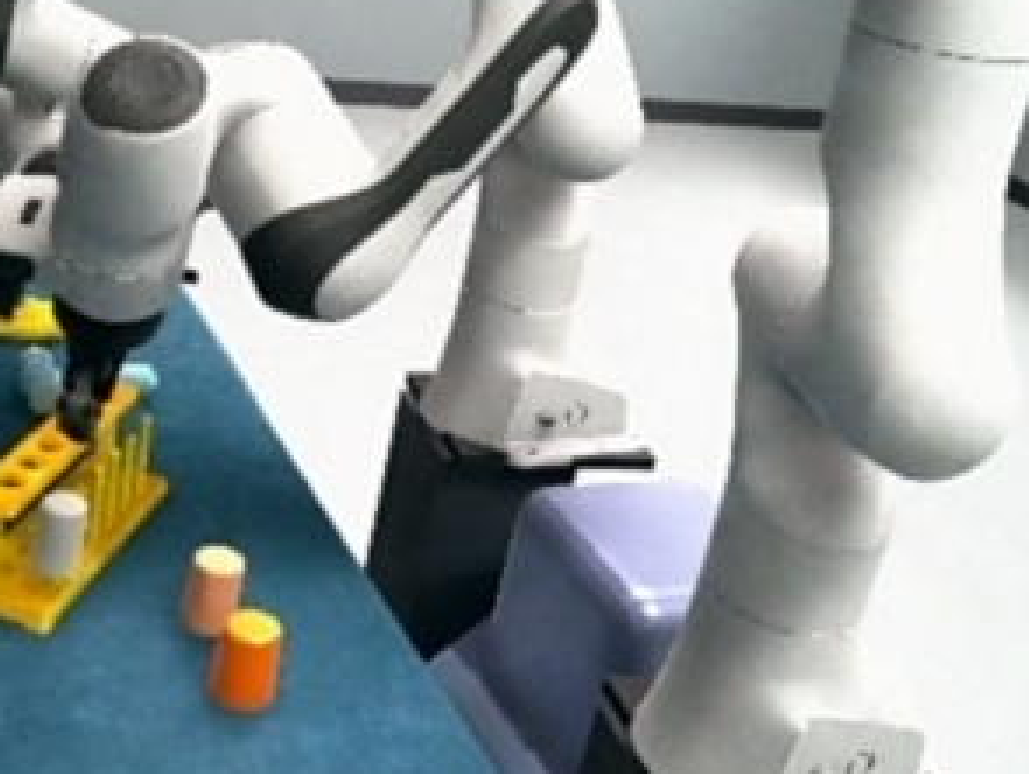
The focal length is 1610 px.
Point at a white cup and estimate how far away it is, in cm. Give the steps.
Pixel: (57, 558)
Opposite edges: (53, 577), (65, 490)
Size in pixels = sqrt((65 - 53)^2 + (577 - 490)^2) = 88 px
Actual size ≈ 6.3 cm
Distance from the camera = focal length * actual size / size in pixels = 1610 * 6.3 / 88 = 115.3 cm
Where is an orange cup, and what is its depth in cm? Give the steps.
Pixel: (250, 663)
Opposite edges: (236, 710), (256, 613)
Size in pixels = sqrt((256 - 236)^2 + (710 - 613)^2) = 99 px
Actual size ≈ 6.7 cm
Distance from the camera = focal length * actual size / size in pixels = 1610 * 6.7 / 99 = 109.0 cm
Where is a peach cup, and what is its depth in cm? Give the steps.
Pixel: (208, 604)
Opposite edges: (201, 636), (224, 546)
Size in pixels = sqrt((224 - 201)^2 + (636 - 546)^2) = 93 px
Actual size ≈ 6.7 cm
Distance from the camera = focal length * actual size / size in pixels = 1610 * 6.7 / 93 = 116.0 cm
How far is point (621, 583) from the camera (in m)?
1.303
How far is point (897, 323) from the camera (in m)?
0.925
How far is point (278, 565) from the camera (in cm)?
128.6
